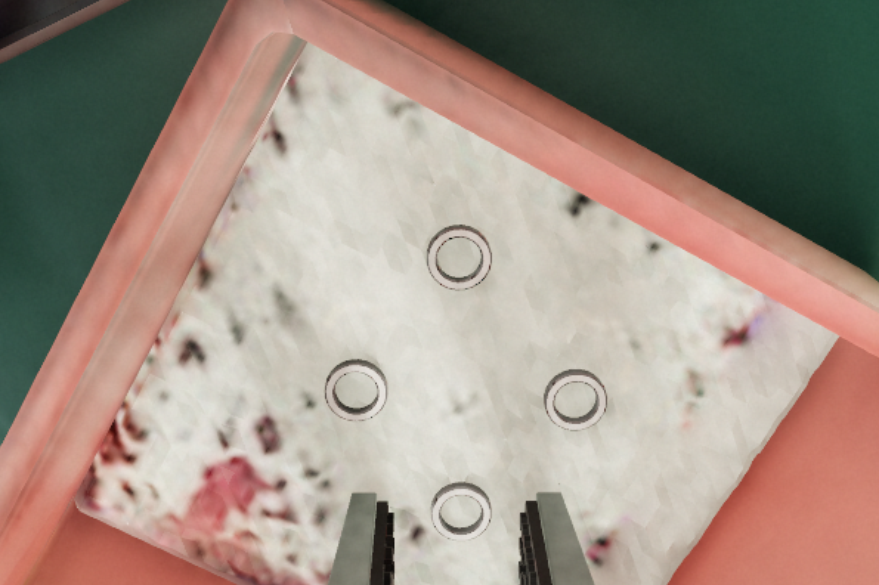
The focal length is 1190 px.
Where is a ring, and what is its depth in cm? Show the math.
Pixel: (600, 406)
Endpoints: (543, 400), (607, 400)
Span in pixels = 607 - 543 = 64 px
Physical span ~ 1.1 cm
Distance = focal length * physical span / span in pixels = 1190 * 1.1 / 64 = 20.5 cm
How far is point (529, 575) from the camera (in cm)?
18.8
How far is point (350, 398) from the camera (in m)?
0.213
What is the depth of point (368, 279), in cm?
20.6
